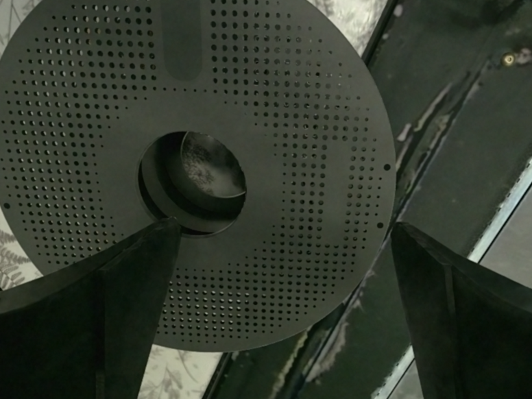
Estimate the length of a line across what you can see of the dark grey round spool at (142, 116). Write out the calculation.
Physical size ≈ 19.7 cm
Endpoints: (12, 35), (373, 260)
Size in pixels = √((373 - 12)² + (260 - 35)²) = 425 px
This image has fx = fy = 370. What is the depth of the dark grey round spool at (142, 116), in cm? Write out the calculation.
Depth = focal length × physical size / size in pixels = 370 × 19.7 / 425 = 17.2 cm
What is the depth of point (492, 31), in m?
0.214
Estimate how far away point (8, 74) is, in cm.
16.7
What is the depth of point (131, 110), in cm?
17.0
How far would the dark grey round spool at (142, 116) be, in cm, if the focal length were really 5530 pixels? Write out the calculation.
Depth = focal length × physical size / size in pixels = 5530 × 19.7 / 425 = 256.3 cm
